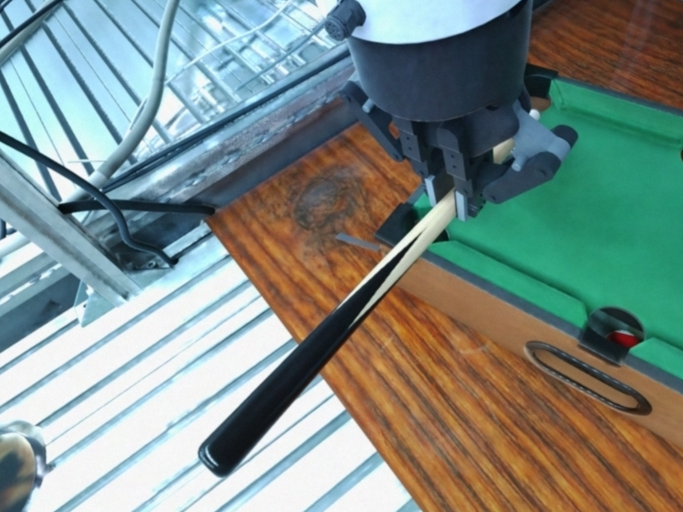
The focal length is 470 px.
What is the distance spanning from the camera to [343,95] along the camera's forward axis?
26.9cm

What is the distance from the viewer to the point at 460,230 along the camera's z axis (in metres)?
0.373

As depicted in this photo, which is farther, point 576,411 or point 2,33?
point 2,33

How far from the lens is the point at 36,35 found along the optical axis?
649 millimetres

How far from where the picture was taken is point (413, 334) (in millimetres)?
396

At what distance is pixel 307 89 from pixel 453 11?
35.6cm

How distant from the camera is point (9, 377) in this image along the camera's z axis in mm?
450

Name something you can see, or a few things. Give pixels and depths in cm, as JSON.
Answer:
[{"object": "grey hose", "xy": [99, 180], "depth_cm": 41.9}]

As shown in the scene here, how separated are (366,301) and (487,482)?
17.4 cm

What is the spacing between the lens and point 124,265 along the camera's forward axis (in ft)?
1.493

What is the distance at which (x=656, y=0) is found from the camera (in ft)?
1.849

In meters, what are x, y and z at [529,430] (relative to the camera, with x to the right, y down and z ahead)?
(0.137, 0.127, 0.341)

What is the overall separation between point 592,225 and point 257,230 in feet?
1.003

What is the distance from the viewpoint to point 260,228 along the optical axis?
48.6 centimetres

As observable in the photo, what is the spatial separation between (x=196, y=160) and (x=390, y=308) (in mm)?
232

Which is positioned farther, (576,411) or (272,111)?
(272,111)

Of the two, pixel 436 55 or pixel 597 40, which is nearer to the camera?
pixel 436 55

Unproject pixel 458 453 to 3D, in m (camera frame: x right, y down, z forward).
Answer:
(0.086, 0.144, 0.342)
